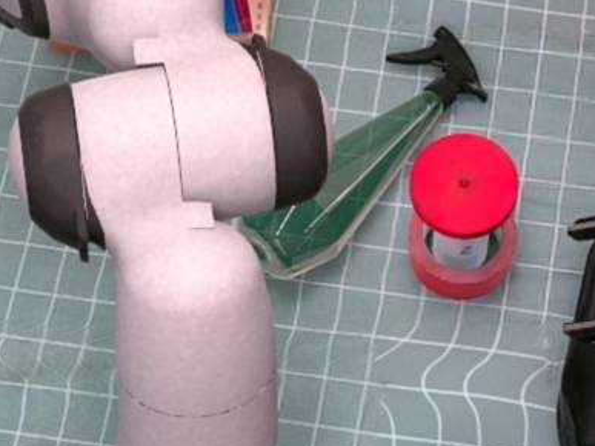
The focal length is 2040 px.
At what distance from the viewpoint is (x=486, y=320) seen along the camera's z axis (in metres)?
1.947

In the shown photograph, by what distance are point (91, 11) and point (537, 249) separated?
0.713m

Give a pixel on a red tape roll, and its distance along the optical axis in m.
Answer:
(442, 277), 1.915 m

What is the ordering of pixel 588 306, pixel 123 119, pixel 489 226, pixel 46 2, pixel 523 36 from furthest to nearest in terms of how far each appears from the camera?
pixel 523 36 > pixel 588 306 > pixel 489 226 > pixel 46 2 > pixel 123 119

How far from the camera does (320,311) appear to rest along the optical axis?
1.957 metres

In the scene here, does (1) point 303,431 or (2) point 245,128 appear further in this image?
(1) point 303,431

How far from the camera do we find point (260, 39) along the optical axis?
138.3 cm

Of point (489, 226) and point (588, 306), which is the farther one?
point (588, 306)

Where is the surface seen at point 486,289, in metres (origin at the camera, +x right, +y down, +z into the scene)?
(0.179, 0.063, 1.944)

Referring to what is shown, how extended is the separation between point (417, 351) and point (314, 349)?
0.097m

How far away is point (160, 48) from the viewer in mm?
1374

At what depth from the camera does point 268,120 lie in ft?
4.407

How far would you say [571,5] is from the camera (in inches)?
81.38

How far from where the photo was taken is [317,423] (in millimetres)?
1916

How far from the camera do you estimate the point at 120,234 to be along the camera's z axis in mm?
1340

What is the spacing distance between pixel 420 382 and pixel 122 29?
2.170 feet

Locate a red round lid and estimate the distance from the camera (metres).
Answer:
(472, 197), 1.820 metres

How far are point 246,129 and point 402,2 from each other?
76.8cm

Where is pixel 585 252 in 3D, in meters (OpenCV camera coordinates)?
(0.275, 0.029, 1.969)
